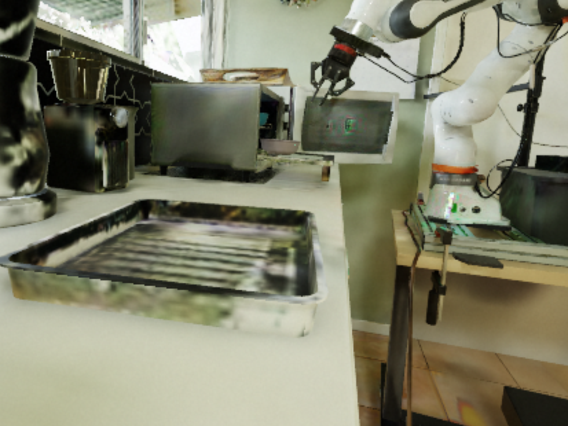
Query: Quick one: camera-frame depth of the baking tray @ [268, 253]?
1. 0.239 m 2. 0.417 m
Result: 2
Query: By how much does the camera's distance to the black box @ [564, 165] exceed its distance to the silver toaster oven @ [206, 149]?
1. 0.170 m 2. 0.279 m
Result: 1
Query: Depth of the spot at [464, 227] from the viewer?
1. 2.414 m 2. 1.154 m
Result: 2
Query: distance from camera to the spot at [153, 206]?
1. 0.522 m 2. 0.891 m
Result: 1
